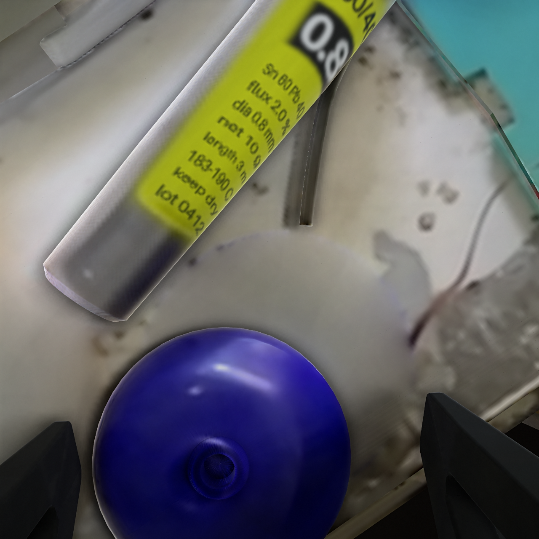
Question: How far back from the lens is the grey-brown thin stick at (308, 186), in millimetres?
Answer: About 117 mm.

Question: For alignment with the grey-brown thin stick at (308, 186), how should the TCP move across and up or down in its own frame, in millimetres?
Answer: 12 mm to the right, 40 mm up.

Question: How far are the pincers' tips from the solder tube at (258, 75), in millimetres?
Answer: About 65 mm.

